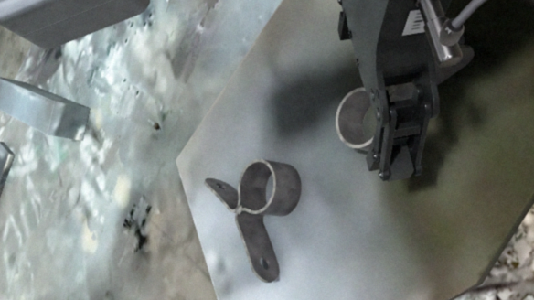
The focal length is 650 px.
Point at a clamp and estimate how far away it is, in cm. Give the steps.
Location: (353, 119)
Edge pixels: (352, 90), (355, 147)
Size in the image = sqrt((355 - 352)^2 + (147 - 90)^2) = 57 px
Real size: about 3.5 cm
Distance = focal length * real size / size in the image = 650 * 3.5 / 57 = 39.9 cm
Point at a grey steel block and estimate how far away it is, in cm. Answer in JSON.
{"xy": [74, 117], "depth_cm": 66.4}
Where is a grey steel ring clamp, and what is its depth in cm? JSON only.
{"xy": [249, 198], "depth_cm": 45.2}
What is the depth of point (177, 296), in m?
0.523
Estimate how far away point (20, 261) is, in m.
0.716
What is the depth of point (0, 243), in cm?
75.8
